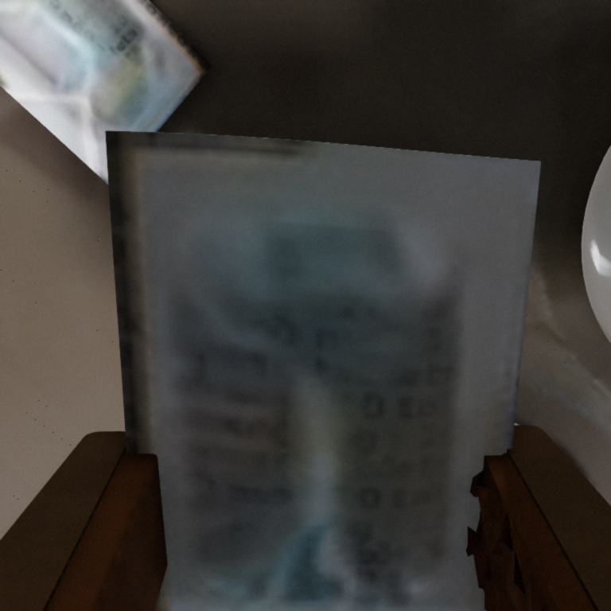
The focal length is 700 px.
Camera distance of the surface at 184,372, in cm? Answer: 6.0 centimeters
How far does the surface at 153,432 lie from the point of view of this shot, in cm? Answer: 6.2 centimeters
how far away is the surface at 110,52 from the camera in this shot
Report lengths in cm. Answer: 15.0 centimeters
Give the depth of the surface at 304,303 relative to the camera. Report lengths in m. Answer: 0.056 meters
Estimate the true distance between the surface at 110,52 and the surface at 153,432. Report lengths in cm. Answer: 11.3 centimeters
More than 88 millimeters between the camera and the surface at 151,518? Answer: No
